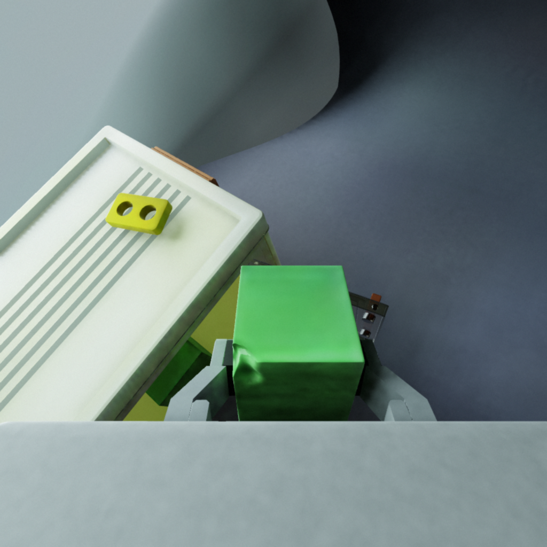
- Depth reading at the point at (56, 227)? Round it. Tell me briefly.
- Estimated at 0.28 meters.
- Hey, which is nearer the camera, the green cube at (275, 333) or the yellow block at (155, 225)? Tell me briefly.
- Closer: the green cube
- closer one? the point at (227, 385) / the point at (287, 154)
Tell me briefly.
- The point at (227, 385), by the look of it.
